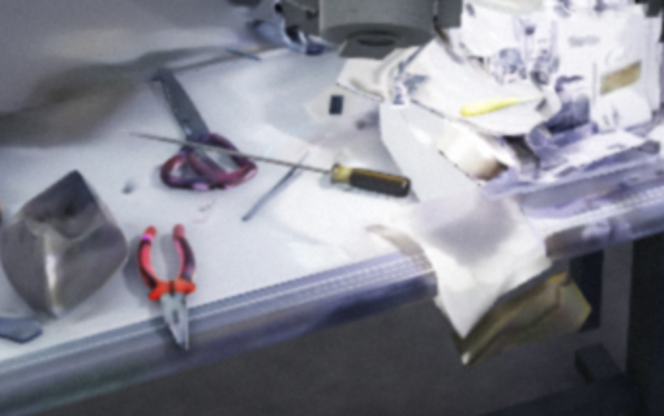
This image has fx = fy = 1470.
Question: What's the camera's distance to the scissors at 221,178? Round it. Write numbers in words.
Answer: One hundred seventy-five centimetres.

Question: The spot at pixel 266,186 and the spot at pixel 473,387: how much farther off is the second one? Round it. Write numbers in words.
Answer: Seventy-six centimetres.

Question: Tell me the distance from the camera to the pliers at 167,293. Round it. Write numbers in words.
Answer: One hundred sixty centimetres.

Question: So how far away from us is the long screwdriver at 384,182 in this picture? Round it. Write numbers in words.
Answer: One hundred seventy-one centimetres.

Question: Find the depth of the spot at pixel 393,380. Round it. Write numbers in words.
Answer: Two hundred fifty-five centimetres.

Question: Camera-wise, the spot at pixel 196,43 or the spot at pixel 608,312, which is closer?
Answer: The spot at pixel 196,43.

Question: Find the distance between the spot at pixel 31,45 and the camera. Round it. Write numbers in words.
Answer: Two hundred seven centimetres.

